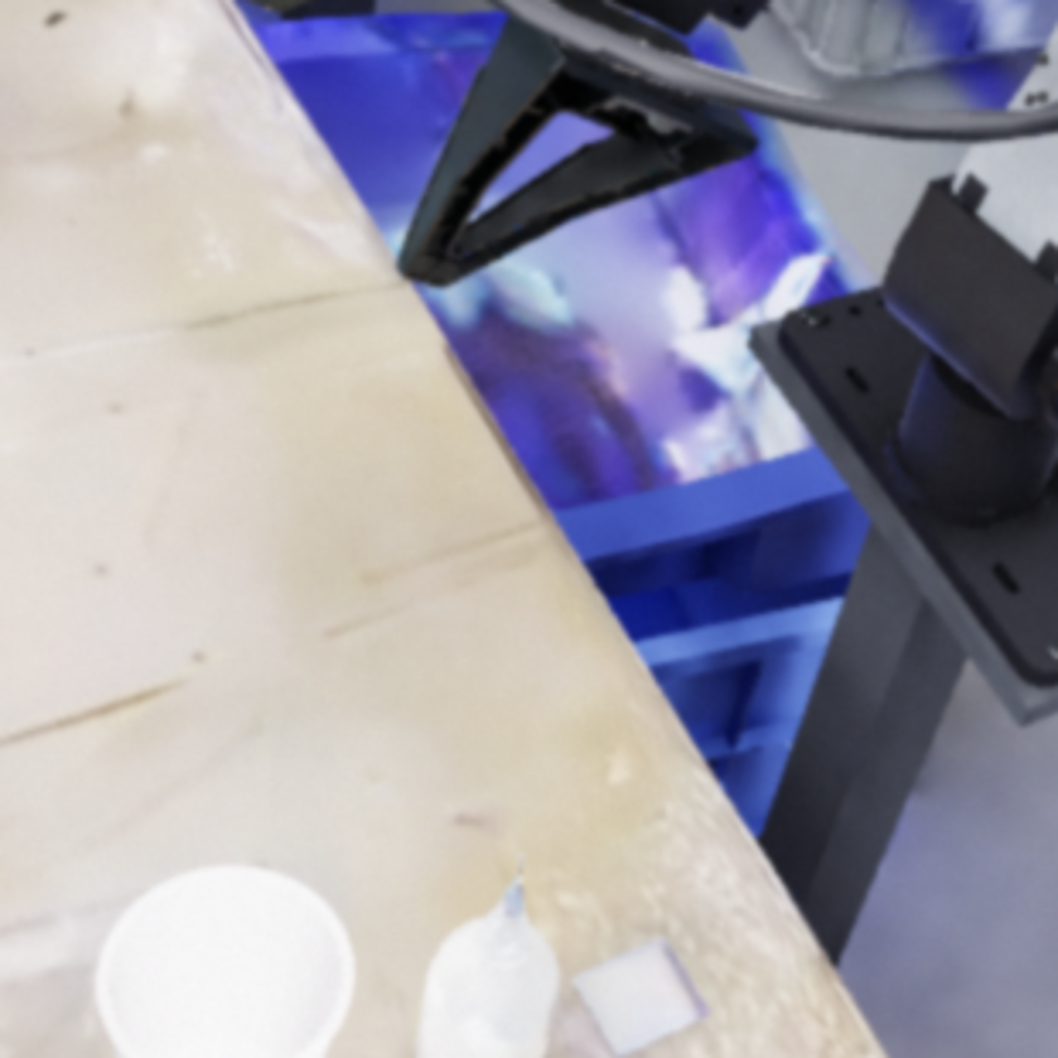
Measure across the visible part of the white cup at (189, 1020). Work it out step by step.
True size ≈ 6.4 cm
Edge pixels: (102, 1020), (344, 1020)
Size in the image = 344 - 102 = 242 px
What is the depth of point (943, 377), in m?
0.87
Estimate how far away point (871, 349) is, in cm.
95.9
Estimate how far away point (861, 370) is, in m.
0.95
